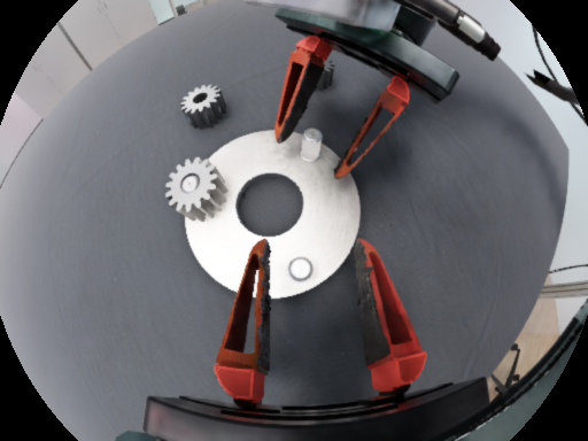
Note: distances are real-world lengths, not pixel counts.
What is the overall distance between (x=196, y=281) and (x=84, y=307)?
0.158 m

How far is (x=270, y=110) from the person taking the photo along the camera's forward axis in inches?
7.52

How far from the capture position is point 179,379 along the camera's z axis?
0.124 meters

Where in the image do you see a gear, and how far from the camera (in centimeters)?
[202,170], 13.5 centimeters

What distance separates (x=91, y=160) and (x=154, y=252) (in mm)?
187

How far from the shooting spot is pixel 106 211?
0.163m

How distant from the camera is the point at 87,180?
0.571 ft

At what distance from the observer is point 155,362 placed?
12.7 centimetres

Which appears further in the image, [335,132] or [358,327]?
[335,132]

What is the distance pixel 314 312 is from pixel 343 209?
79 millimetres

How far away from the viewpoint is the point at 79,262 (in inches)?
5.80

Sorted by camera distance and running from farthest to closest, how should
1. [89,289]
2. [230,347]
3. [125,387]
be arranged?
1. [89,289]
2. [125,387]
3. [230,347]

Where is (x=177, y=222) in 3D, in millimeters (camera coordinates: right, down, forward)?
(-98, 1, 160)

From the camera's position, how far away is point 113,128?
19.5 cm

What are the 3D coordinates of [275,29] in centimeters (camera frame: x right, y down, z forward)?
(-3.1, -31.3, 24.8)

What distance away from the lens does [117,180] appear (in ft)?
0.566

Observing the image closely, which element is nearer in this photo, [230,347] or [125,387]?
[230,347]

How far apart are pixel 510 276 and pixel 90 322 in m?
0.460
